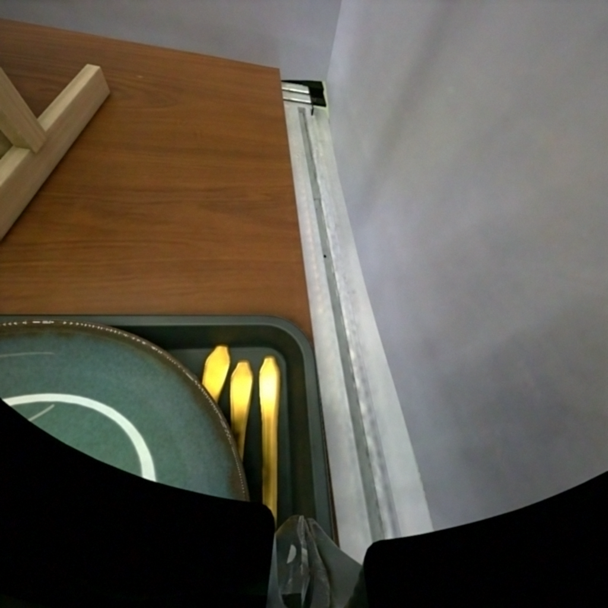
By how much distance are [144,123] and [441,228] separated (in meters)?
0.315

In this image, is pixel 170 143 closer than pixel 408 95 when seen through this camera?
No

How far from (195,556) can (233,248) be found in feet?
0.672

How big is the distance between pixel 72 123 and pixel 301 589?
35.4 cm

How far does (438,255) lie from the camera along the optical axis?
14.9 cm

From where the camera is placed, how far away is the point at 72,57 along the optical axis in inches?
11.56

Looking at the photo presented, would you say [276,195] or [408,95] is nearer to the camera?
[408,95]

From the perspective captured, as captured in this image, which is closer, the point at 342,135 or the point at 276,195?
the point at 276,195

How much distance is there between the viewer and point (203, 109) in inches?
11.44

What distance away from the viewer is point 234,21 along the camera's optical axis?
330 millimetres

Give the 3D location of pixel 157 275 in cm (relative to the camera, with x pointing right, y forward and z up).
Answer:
(-11.0, 18.1, 2.1)

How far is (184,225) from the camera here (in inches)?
8.12

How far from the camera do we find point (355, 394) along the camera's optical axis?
19.0 centimetres

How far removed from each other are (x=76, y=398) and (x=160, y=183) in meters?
0.188

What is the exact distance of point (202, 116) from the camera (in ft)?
0.930

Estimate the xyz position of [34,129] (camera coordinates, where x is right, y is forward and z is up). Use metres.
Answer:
(-0.209, 0.188, 0.135)

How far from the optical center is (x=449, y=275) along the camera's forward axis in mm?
141

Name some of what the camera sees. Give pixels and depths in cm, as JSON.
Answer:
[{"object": "gold utensil", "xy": [270, 469], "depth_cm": 13.3}]
